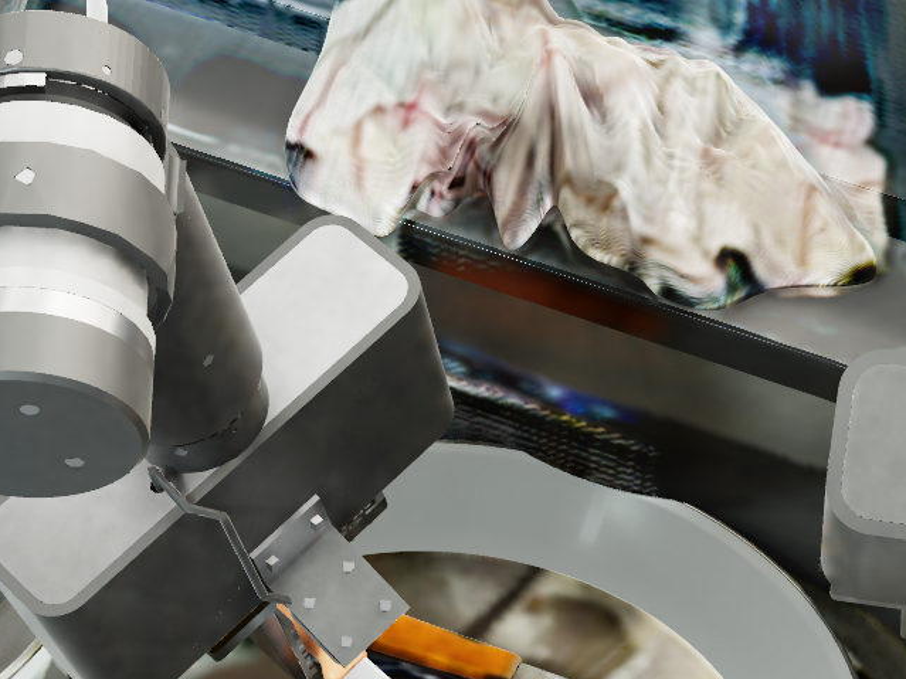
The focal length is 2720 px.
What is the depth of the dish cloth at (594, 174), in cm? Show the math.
Actual size: about 19.5 cm
Edge pixels: (324, 40), (822, 287)
Size in the image = sqrt((822 - 324)^2 + (287 - 40)^2) = 556 px
Distance = focal length * actual size / size in the image = 2720 * 19.5 / 556 = 95.4 cm
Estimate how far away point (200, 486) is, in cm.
76.2
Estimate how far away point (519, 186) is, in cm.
92.9
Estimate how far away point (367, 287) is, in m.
0.787
